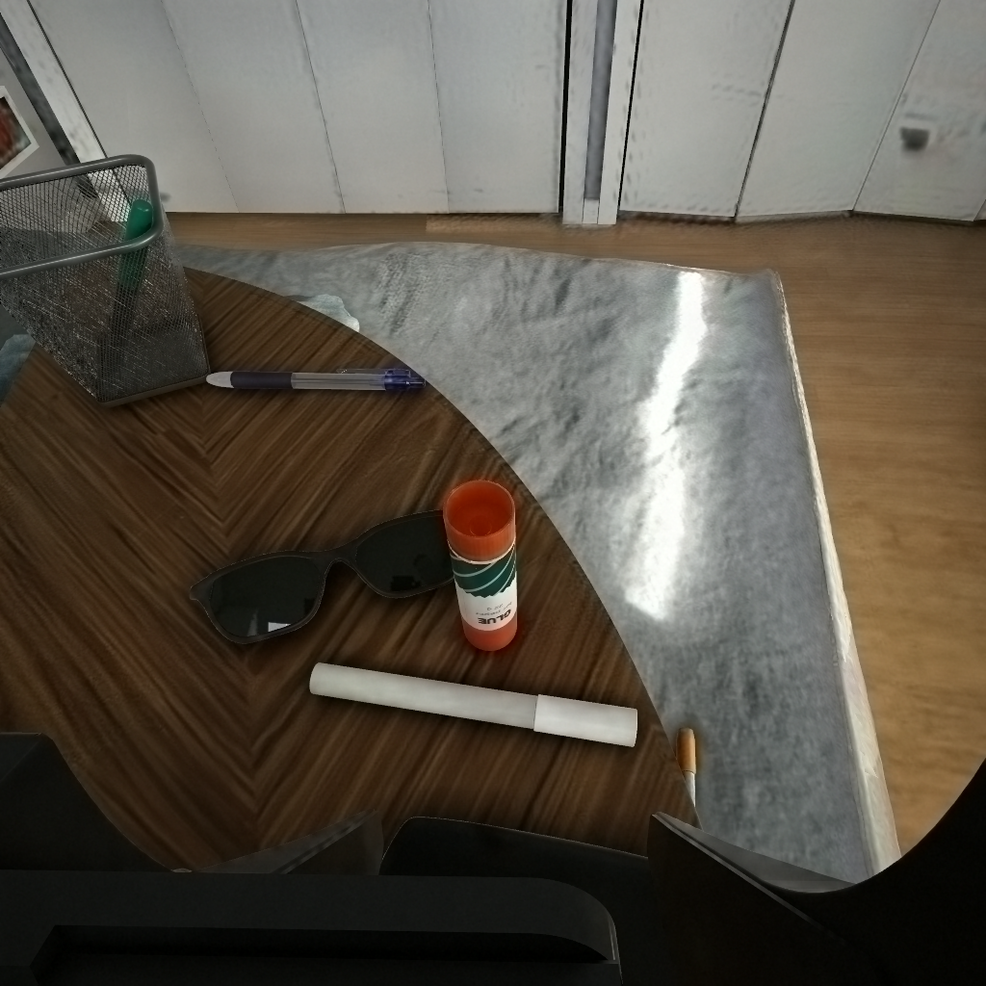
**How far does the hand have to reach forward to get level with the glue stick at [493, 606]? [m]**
0.132m along the approach axis.

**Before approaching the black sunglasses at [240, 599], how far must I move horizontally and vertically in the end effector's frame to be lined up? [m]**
Move 0.130m left and 0.050m down.

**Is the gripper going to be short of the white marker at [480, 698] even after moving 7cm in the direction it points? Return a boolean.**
True

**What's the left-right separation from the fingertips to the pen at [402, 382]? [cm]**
Maybe 6.9cm left.

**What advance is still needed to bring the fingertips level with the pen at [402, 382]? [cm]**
30.2cm forward.

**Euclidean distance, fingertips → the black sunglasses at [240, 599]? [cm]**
The gap is 21.4cm.

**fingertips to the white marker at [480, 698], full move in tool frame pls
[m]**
The gripper should go 0.014m left, 0.075m down and 0.125m forward.

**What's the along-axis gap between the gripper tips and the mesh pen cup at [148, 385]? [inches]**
It's 11.8in.

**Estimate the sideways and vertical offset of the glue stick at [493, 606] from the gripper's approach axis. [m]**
You'd move 0.008m left and 0.031m down.

